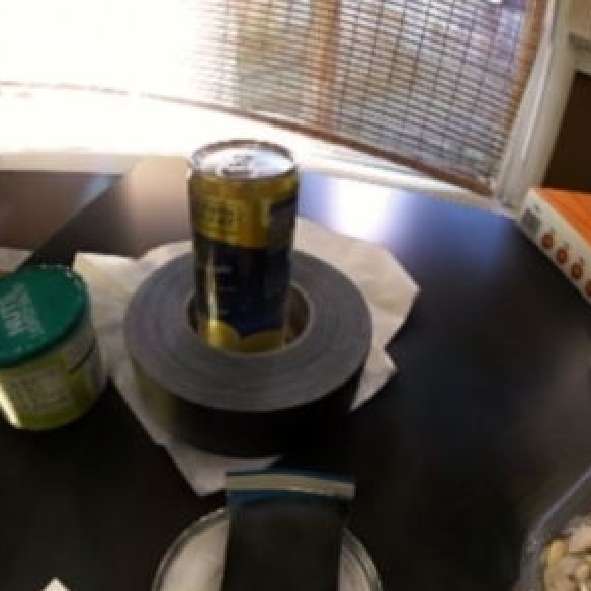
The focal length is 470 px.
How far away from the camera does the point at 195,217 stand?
23.3 centimetres

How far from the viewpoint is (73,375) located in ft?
0.820

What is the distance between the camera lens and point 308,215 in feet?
1.600

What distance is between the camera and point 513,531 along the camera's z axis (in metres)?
0.230

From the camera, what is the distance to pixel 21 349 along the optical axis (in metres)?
0.220

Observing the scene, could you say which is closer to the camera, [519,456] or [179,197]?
[519,456]

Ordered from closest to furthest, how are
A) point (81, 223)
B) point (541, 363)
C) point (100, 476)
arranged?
point (100, 476) < point (541, 363) < point (81, 223)

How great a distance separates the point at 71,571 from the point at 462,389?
0.274 m

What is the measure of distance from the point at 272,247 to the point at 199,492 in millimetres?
134

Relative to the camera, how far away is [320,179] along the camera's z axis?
1.853 feet

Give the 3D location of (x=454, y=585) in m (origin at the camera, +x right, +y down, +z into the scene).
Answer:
(0.088, 0.147, 0.203)

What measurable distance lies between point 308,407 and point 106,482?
0.402ft

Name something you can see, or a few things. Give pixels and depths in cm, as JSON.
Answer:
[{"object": "green lidded jar", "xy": [53, 389], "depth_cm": 24.1}, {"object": "thick dark ring", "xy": [284, 395], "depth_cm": 23.7}]

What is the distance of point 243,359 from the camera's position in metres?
0.255

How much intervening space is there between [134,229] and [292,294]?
216 millimetres

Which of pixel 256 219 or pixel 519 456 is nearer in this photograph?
pixel 256 219

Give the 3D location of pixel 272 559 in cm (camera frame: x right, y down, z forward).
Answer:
(-0.6, 9.0, 14.2)

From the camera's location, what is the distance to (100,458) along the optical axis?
24.6cm
